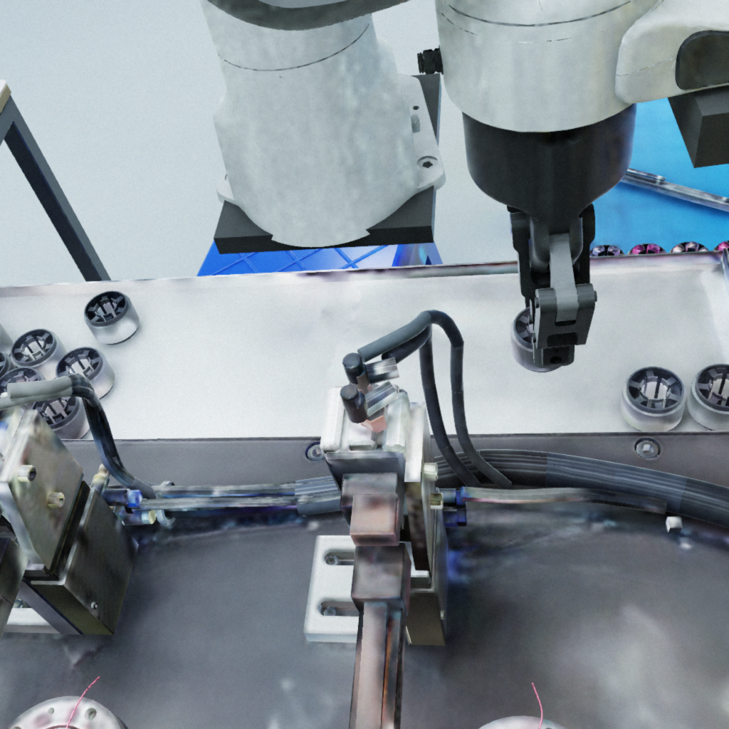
the slender grey rod at (710, 199) depth value ... 771 mm
greater camera distance (the hoses at (410, 330), the point at (653, 631)) ... The point at (653, 631)
more remote of the point at (483, 570) and the point at (466, 335) ... The point at (466, 335)
camera range to the grey stator core at (643, 389) ... 500 mm
